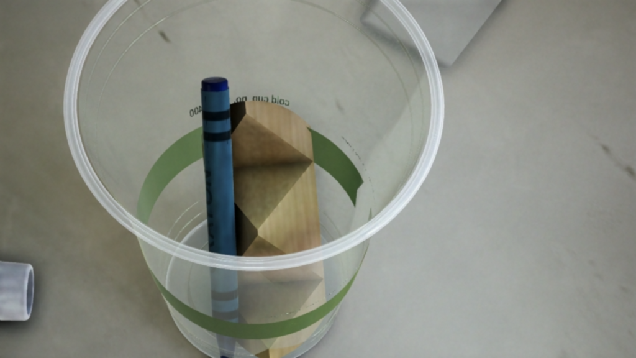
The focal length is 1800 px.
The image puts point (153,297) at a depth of 54.1 centimeters.
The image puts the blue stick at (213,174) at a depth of 50.5 centimeters.
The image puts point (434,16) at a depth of 58.9 centimeters.
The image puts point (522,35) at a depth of 59.0 centimeters.
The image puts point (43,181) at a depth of 55.8 centimeters.
